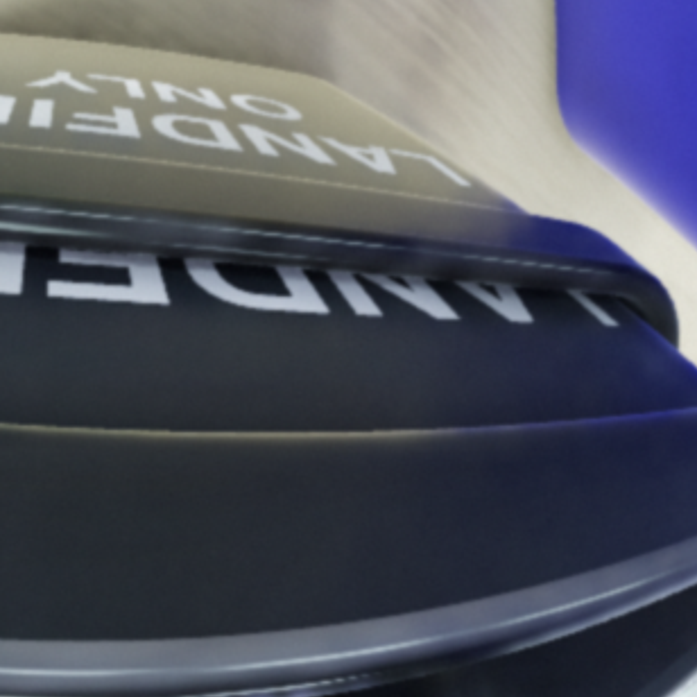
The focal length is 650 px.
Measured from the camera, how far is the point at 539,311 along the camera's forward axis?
0.087 meters

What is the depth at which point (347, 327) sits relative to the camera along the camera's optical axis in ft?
0.222

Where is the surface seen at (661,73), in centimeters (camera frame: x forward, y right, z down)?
(19.4, 11.2, -8.9)

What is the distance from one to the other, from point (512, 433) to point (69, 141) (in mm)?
73

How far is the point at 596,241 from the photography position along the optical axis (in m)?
0.100

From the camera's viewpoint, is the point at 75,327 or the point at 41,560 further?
the point at 75,327

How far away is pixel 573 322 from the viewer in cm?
8.8

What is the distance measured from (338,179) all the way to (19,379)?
70 millimetres

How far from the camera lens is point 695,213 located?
0.205 meters

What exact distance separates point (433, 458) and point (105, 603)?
0.025m

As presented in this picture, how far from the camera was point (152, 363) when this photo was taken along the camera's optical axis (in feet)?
0.172

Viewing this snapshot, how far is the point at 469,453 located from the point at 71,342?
0.033m

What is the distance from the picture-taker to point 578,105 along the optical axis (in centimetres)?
25.1

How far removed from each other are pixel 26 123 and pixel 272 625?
88 millimetres

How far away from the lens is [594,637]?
0.422ft

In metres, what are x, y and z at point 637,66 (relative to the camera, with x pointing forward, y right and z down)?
(0.206, 0.108, -0.096)

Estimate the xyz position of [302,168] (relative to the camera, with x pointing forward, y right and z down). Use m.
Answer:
(0.104, -0.007, -0.029)

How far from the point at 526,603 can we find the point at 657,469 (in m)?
0.023

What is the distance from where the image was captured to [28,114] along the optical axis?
0.092 meters

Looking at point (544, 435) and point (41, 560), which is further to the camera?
point (544, 435)
